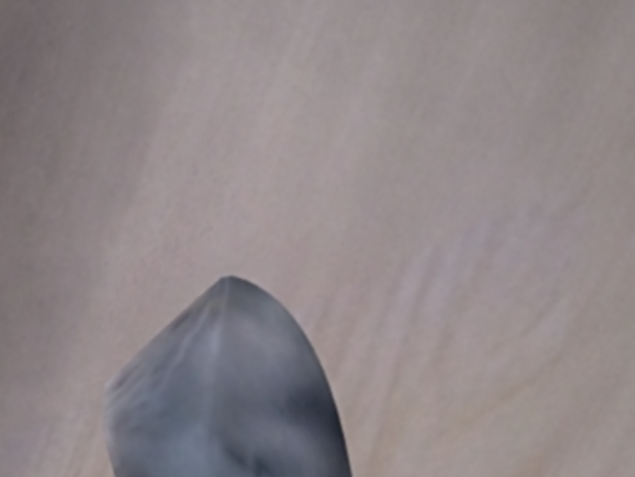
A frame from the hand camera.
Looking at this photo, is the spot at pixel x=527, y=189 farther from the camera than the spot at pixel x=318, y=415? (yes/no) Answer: yes
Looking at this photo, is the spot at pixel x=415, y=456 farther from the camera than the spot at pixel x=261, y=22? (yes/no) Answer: yes
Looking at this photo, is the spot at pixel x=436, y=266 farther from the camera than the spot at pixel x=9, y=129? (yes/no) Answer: yes
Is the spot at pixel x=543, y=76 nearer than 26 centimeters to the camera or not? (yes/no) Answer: yes
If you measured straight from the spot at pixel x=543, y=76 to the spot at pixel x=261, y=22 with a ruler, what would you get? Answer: about 4.0 centimeters
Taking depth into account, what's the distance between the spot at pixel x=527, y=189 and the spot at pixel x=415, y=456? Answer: about 4.5 centimeters
